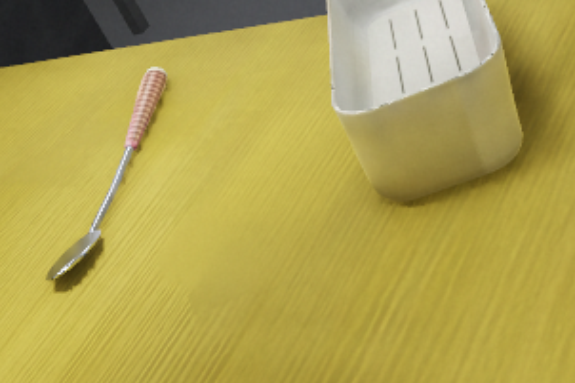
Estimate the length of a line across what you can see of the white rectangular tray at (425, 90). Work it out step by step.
Physical size ≈ 7.1 cm
Opposite edges: (331, 99), (498, 34)
Apparent size = √((498 − 331)² + (99 − 34)²) = 179 px
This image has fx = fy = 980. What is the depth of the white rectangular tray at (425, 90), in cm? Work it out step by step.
Distance from the camera = focal length × physical size / apparent size = 980 × 7.1 / 179 = 38.9 cm
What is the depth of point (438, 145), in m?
0.394
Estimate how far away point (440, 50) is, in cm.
46.3
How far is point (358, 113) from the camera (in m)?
0.389
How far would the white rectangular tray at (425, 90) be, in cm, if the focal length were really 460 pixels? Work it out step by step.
Distance from the camera = focal length × physical size / apparent size = 460 × 7.1 / 179 = 18.2 cm
